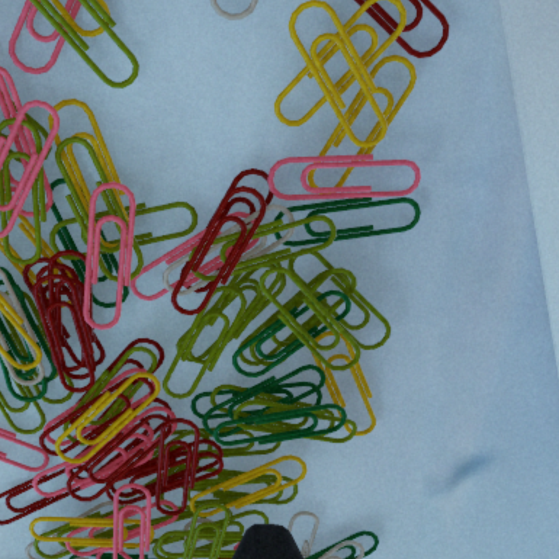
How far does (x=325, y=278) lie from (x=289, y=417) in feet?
0.10

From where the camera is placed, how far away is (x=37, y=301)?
17.6cm

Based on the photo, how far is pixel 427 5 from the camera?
166mm

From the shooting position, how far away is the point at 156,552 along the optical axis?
0.21 m

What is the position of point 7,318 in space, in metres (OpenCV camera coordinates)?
(-0.052, 0.007, 0.178)

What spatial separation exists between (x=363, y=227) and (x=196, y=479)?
0.217 ft

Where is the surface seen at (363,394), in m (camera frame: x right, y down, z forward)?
(0.018, 0.025, 0.201)

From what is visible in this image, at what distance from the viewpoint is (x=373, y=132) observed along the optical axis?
0.575ft

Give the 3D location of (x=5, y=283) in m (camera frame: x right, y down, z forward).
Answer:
(-0.052, 0.001, 0.176)

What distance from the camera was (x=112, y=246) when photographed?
6.93 inches

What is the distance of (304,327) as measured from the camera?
189 mm

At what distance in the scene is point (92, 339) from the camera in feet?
0.61

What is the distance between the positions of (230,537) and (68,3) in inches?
4.69

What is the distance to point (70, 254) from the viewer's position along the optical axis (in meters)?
0.17

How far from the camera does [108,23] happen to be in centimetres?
15.9
